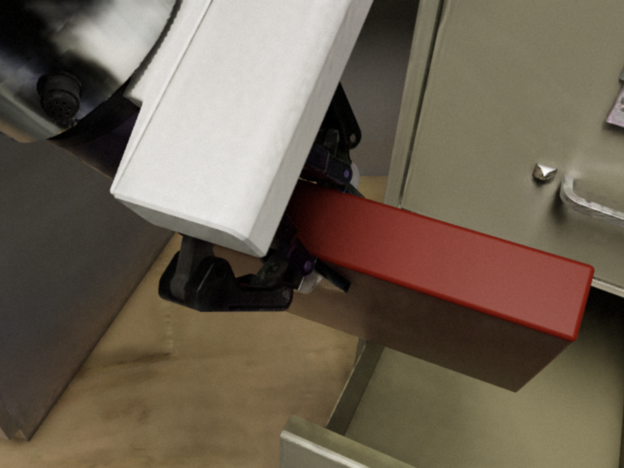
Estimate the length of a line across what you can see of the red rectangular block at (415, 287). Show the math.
True size ~ 13.3 cm
Opposite edges: (319, 259), (577, 336)
Apparent size = sqrt((577 - 319)**2 + (336 - 259)**2) = 269 px
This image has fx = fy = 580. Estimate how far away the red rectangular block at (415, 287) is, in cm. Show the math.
Distance from the camera = focal length * true size / apparent size = 580 * 13.3 / 269 = 28.7 cm
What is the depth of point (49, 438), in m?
0.794
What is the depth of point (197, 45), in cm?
15.4
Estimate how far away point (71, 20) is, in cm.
15.7
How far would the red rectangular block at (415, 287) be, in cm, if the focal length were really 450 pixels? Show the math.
Distance from the camera = focal length * true size / apparent size = 450 * 13.3 / 269 = 22.2 cm
